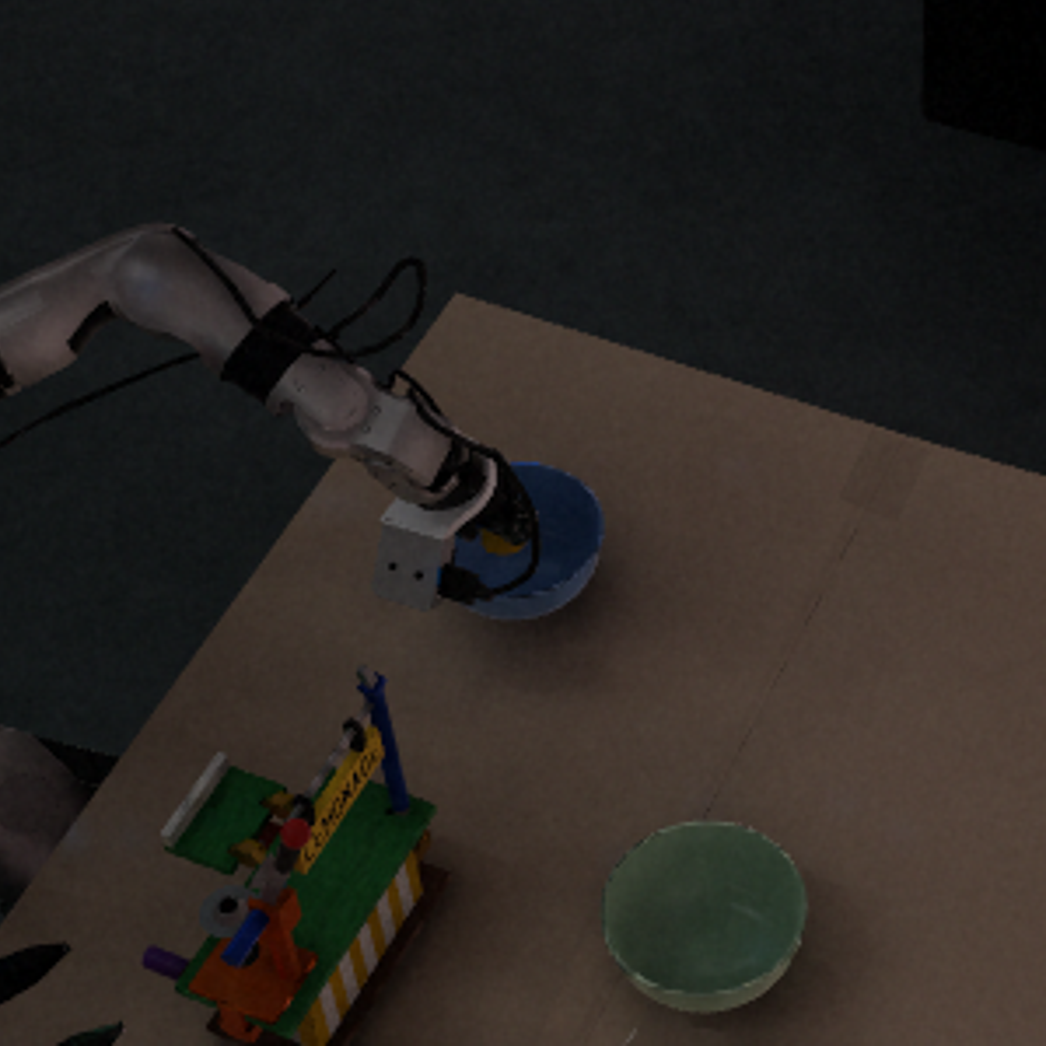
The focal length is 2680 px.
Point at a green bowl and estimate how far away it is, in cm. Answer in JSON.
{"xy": [701, 939], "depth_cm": 173.9}
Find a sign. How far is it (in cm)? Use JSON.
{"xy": [365, 739], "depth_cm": 162.8}
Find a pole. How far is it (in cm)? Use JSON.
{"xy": [376, 687], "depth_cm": 162.3}
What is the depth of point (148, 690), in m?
2.889
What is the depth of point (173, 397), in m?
3.197
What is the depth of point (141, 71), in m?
3.629
